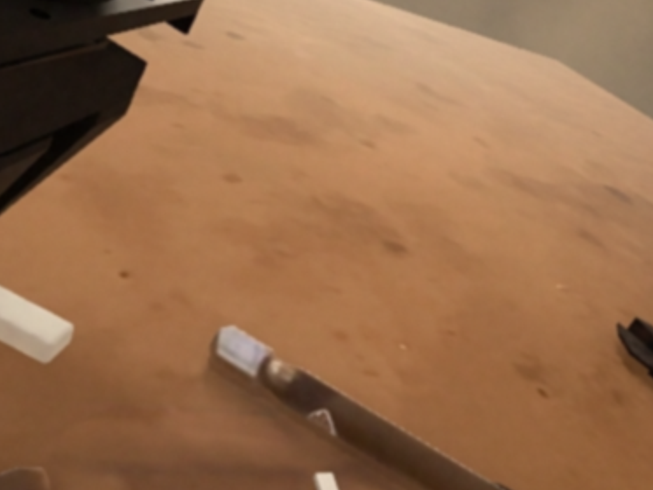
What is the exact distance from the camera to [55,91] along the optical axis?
0.14 meters

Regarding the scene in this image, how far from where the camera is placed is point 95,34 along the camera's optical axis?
0.13 m

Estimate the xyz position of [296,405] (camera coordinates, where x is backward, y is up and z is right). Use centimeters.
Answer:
(-26.1, -6.0, -1.2)

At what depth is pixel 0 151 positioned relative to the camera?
0.409ft

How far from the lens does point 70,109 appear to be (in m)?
0.14

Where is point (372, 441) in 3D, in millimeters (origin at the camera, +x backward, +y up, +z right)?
(-256, -72, 17)

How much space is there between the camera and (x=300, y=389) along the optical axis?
0.26m

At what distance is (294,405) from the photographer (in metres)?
0.26

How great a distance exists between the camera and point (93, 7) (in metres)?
0.13

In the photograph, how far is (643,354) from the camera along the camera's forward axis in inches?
15.60

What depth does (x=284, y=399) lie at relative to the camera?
0.859 ft

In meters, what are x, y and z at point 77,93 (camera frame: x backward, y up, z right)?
(-0.143, 0.035, -0.057)
